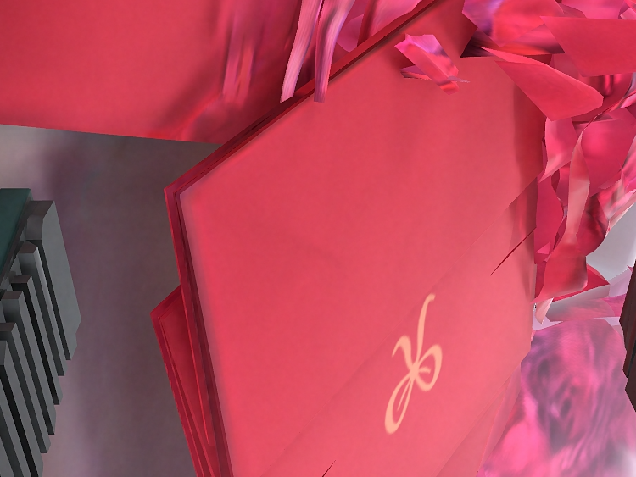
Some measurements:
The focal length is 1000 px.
Within 3 cm, is the end effector aimed at the spot at pixel (465,143)? Write 1 for yes and 0 for no. 0
Within 3.7 cm, is the end effector aimed at the spot at pixel (432,46)? Write 1 for yes and 0 for no. 1
Operator check: the spot at pixel (630,163) left or right of TCP? Pretty sure it's right.
fingertips to the spot at pixel (432,46), forward component along the approach axis only? Approx. 6.9 cm.
Would the gripper still be short of the spot at pixel (465,143) after advancing 20 cm in the direction it points? Write 1 for yes and 0 for no. 0
Determine the axial distance between the fingertips and the spot at pixel (630,163). Close to 11.0 cm.
